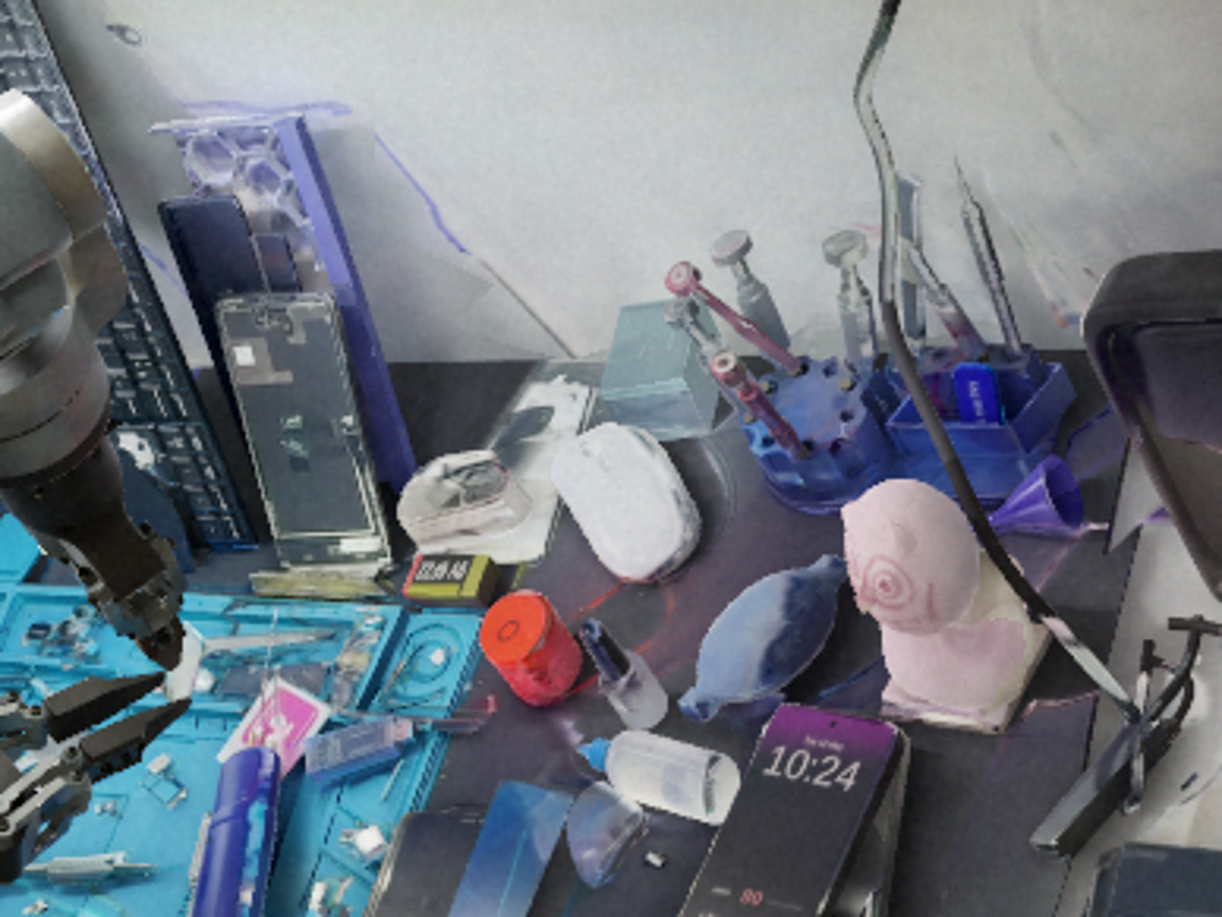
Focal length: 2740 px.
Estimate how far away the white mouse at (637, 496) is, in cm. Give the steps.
Actual span ≈ 5.7 cm
Edge pixels: (582, 530), (676, 472)
Apparent span = √((676 − 582)² + (530 − 472)²) = 110 px
Depth = focal length × actual span ÷ apparent span = 2740 × 5.7 ÷ 110 = 142.0 cm
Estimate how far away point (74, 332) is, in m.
1.033
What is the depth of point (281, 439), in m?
1.470
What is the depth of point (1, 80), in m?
1.377
